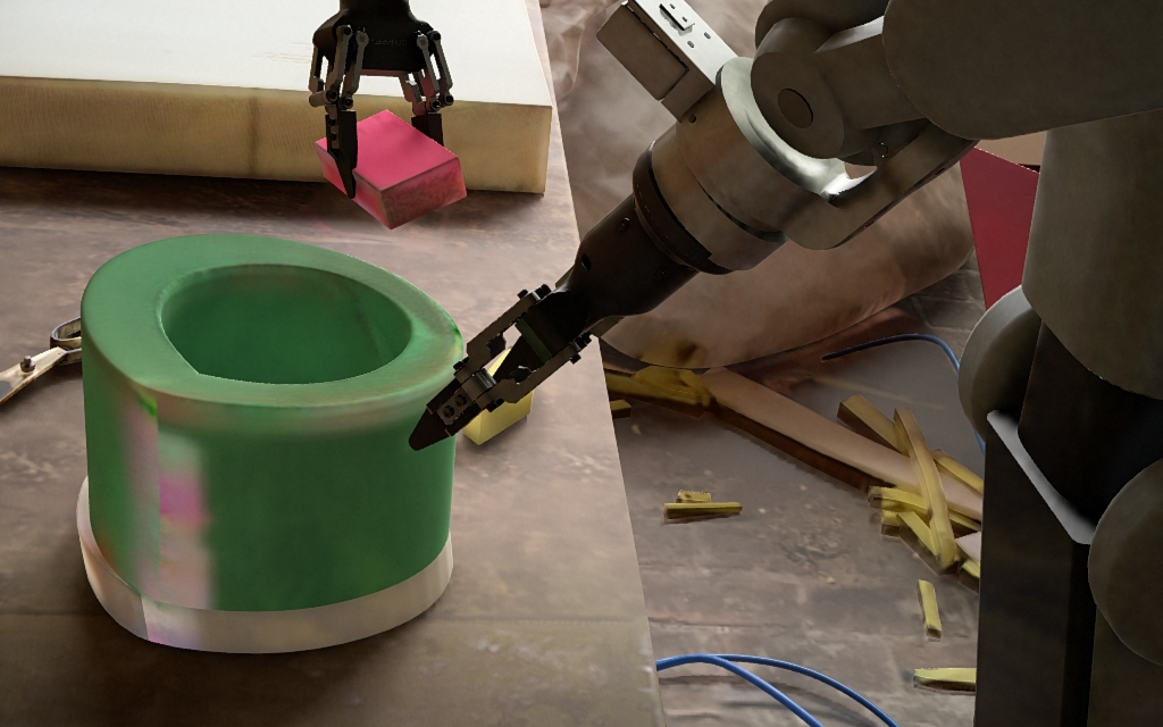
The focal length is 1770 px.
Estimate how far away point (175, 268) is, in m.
1.103
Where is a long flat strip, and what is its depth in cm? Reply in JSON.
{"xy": [825, 440], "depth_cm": 276.3}
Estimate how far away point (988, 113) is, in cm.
64.4
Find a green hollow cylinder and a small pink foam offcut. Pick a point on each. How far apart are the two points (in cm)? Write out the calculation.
Green hollow cylinder: at (208, 512), depth ≈ 100.5 cm
Small pink foam offcut: at (396, 160), depth ≈ 123.4 cm
Offset across the image ≈ 24.1 cm
Depth offset = 123.4 - 100.5 = 22.9 cm
Straight-line distance = √(offset across the image² + depth offset²) = √(24.1² + 22.9²) = 33.2 cm
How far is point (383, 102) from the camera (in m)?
1.642
